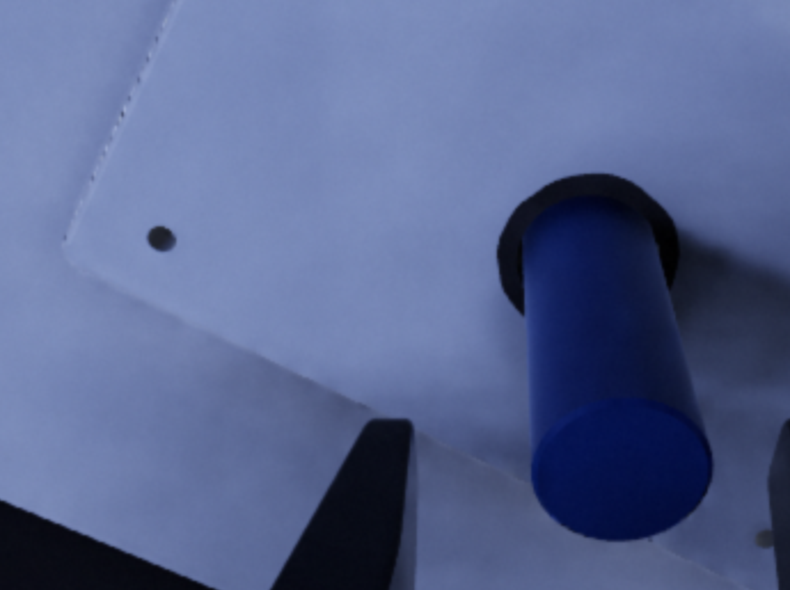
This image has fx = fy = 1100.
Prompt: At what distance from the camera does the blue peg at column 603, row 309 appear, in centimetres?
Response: 10.6 cm.

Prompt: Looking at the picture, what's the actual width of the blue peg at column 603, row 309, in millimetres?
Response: 15 mm.

